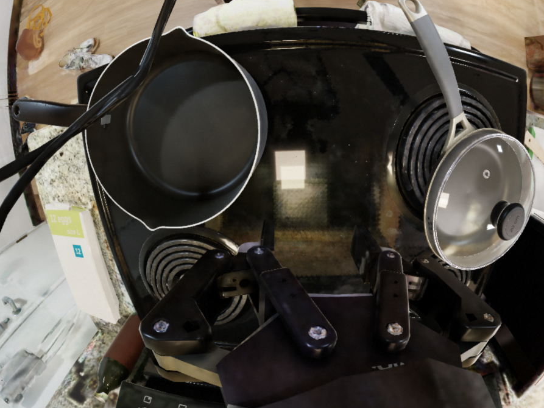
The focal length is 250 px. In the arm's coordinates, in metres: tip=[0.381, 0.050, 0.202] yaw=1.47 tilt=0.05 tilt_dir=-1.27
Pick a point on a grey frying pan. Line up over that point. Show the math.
Grey frying pan: pixel (437, 61)
Going straight down, the gripper lands at: (302, 170)
Error right in the picture ≈ 0.129 m
Error up in the picture ≈ 0.153 m
Picture right, in the arm's axes = (cos(yaw), sin(yaw)) = (cos(1.47), sin(1.47)) = (0.101, 0.995)
Picture up, in the arm's axes = (-sin(yaw), cos(yaw)) = (-0.995, 0.101)
Move = error right * picture right + error up * picture up = 0.129 * (0.101, 0.995) + 0.153 * (-0.995, 0.101) = (-0.139, 0.144) m
Goal = tip + move = (0.381, 0.050) + (-0.139, 0.144) = (0.242, 0.194) m
Distance to move = sqrt((-0.139)^2 + 0.144^2) = 0.200 m
Lined up before moving (within 0.02 m)? 0.200 >= 0.02, so no
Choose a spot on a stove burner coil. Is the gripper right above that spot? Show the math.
Stove burner coil: pixel (408, 140)
Going straight down, the gripper lands at: (302, 170)
Error right in the picture ≈ 0.139 m
Error up in the picture ≈ 0.057 m
Picture right, in the arm's axes = (cos(yaw), sin(yaw)) = (cos(1.47), sin(1.47)) = (0.101, 0.995)
Picture up, in the arm's axes = (-sin(yaw), cos(yaw)) = (-0.995, 0.101)
Move = error right * picture right + error up * picture up = 0.139 * (0.101, 0.995) + 0.057 * (-0.995, 0.101) = (-0.043, 0.144) m
Goal = tip + move = (0.381, 0.050) + (-0.043, 0.144) = (0.338, 0.194) m
Distance to move = sqrt((-0.043)^2 + 0.144^2) = 0.150 m
Lined up (within 0.02 m)? 0.150 >= 0.02, so no
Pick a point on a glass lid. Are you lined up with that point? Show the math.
Glass lid: pixel (501, 171)
Going straight down, the gripper lands at: (302, 170)
Error right in the picture ≈ 0.252 m
Error up in the picture ≈ 0.050 m
Picture right, in the arm's axes = (cos(yaw), sin(yaw)) = (cos(1.47), sin(1.47)) = (0.101, 0.995)
Picture up, in the arm's axes = (-sin(yaw), cos(yaw)) = (-0.995, 0.101)
Move = error right * picture right + error up * picture up = 0.252 * (0.101, 0.995) + 0.050 * (-0.995, 0.101) = (-0.024, 0.256) m
Goal = tip + move = (0.381, 0.050) + (-0.024, 0.256) = (0.357, 0.306) m
Distance to move = sqrt((-0.024)^2 + 0.256^2) = 0.257 m
Lined up (within 0.02 m)? 0.257 >= 0.02, so no
